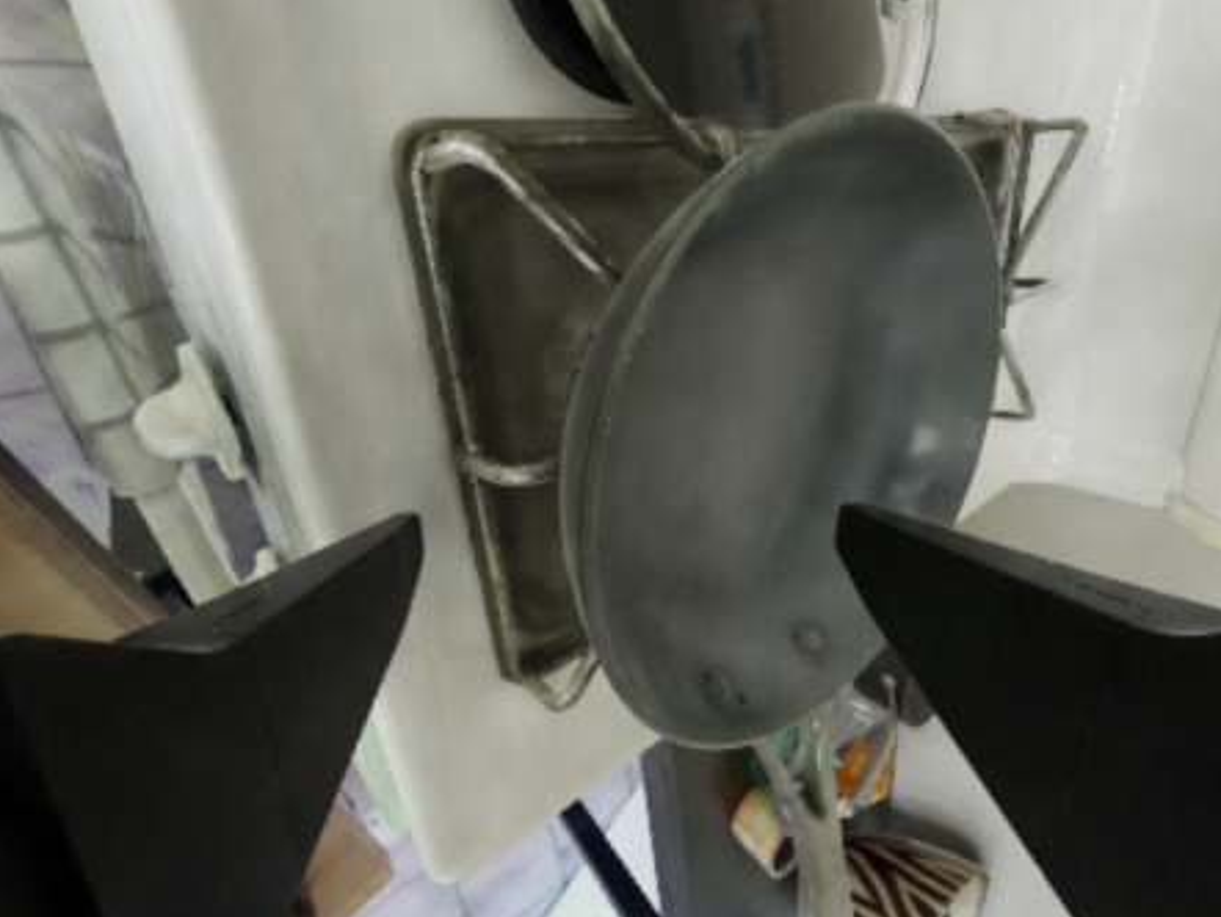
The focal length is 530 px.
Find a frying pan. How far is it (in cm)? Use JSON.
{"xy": [785, 330], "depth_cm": 21.1}
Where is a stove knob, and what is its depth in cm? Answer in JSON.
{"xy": [172, 432], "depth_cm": 18.1}
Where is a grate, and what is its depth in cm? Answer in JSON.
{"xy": [482, 150], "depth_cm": 14.0}
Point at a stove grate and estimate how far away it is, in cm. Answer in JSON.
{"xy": [995, 114], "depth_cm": 29.1}
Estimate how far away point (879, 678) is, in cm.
69.2
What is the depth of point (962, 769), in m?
0.857
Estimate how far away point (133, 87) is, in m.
0.146
